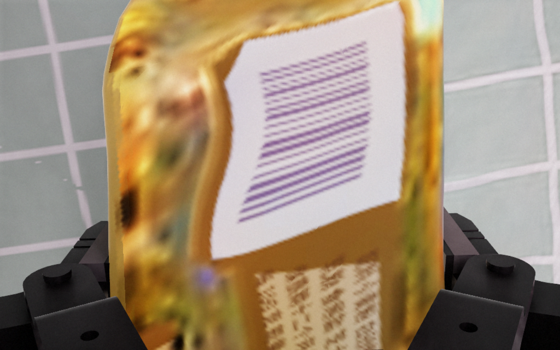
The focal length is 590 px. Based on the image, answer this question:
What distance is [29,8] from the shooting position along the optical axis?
0.225 m

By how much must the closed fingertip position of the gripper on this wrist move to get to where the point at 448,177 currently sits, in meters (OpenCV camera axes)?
(0.068, -0.014, 0.085)

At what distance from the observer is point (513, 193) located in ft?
0.787

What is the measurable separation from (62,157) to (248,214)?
0.147 metres

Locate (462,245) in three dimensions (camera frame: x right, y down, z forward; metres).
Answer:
(0.037, 0.014, 0.120)

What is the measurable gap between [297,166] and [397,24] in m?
0.031

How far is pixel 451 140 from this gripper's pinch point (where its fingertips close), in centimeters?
11.1

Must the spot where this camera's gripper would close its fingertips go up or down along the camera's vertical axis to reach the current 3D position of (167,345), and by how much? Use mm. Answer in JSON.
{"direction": "down", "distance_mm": 18}

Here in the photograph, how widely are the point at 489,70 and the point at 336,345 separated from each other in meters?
0.156

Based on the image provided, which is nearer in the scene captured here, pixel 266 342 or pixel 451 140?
pixel 266 342

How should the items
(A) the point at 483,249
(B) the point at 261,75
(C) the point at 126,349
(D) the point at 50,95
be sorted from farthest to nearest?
(D) the point at 50,95
(A) the point at 483,249
(B) the point at 261,75
(C) the point at 126,349

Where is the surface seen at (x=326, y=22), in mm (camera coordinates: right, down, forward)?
(8, -27, 105)

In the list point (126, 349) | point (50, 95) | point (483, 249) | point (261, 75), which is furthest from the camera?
point (50, 95)

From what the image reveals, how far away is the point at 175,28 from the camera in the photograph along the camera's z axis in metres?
0.110

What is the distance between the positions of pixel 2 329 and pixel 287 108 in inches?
2.47

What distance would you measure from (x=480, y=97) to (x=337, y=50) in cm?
14.6

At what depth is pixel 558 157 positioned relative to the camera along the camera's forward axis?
0.238 metres

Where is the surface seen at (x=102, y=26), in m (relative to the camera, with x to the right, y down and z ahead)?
(-0.068, -0.057, 0.227)

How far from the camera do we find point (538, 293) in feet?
0.359

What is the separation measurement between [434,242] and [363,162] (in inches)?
0.79

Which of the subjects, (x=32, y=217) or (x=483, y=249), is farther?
(x=32, y=217)

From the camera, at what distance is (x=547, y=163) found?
0.781ft

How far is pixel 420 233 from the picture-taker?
0.108m

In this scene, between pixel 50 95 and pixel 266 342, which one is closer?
pixel 266 342

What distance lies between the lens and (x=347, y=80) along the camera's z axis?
105 mm

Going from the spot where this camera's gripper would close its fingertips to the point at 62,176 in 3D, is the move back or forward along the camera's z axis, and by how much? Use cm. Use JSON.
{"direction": "forward", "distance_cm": 8.2}

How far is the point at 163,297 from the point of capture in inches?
4.51
